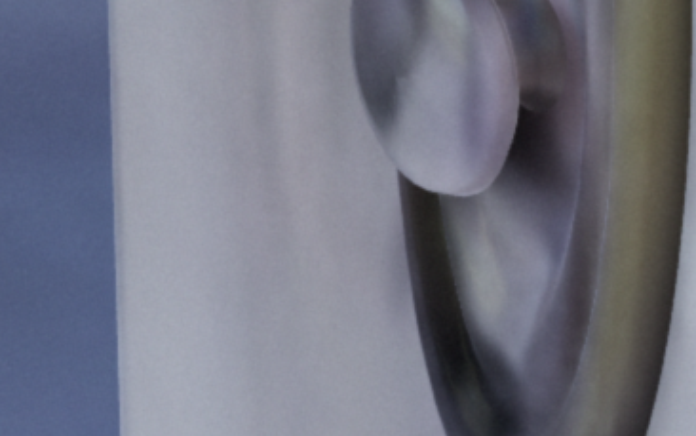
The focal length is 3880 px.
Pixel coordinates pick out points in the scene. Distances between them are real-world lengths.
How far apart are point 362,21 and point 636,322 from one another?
4.1 cm

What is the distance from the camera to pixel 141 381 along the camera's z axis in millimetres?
493

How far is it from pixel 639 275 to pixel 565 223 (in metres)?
0.014

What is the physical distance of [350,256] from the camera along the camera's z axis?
0.443 m

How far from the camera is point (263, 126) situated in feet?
1.477

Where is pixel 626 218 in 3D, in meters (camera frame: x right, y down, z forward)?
(0.028, 0.000, 0.384)

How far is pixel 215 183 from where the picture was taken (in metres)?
0.463

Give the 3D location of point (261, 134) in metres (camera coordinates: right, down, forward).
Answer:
(-0.010, -0.010, 0.451)

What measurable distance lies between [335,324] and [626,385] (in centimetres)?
6.2

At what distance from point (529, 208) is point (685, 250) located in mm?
23

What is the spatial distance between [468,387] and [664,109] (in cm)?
5.3

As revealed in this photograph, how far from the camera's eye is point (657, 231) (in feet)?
1.262

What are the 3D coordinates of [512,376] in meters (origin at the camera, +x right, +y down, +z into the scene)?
(0.017, 0.017, 0.410)

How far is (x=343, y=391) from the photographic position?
1.477ft

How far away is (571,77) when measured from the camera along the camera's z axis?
0.391 metres

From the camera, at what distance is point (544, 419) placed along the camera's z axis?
0.409 metres

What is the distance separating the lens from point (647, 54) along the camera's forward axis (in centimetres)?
37.6

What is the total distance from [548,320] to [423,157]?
24mm
